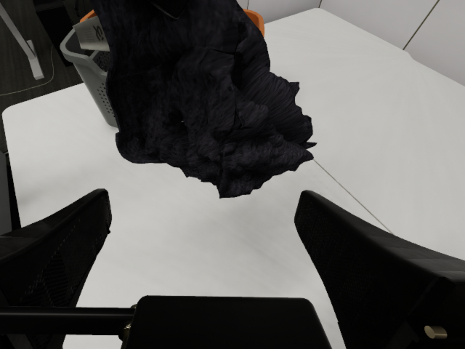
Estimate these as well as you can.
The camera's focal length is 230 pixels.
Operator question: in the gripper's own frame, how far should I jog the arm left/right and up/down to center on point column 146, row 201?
121 millimeters left and 195 millimeters down.
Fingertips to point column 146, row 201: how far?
371 millimeters.
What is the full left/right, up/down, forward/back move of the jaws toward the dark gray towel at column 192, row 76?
9 millimeters left, 58 millimeters up and 61 millimeters forward.
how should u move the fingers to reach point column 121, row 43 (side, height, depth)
61 millimeters left, 78 millimeters up and 89 millimeters forward.
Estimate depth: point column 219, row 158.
154 millimeters.
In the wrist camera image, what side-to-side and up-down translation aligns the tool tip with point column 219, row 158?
9 millimeters right and 9 millimeters up.
